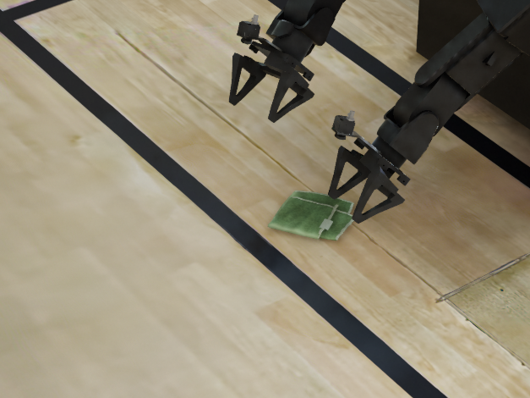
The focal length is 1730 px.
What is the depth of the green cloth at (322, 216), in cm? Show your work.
True size ≈ 11.9 cm
Opposite edges: (280, 206), (351, 223)
Size in pixels = √((351 − 280)² + (223 − 206)²) = 73 px
Depth = focal length × true size ÷ size in pixels = 1730 × 11.9 ÷ 73 = 282.0 cm
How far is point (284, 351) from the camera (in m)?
2.47
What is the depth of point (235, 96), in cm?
276.6
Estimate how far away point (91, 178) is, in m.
2.79
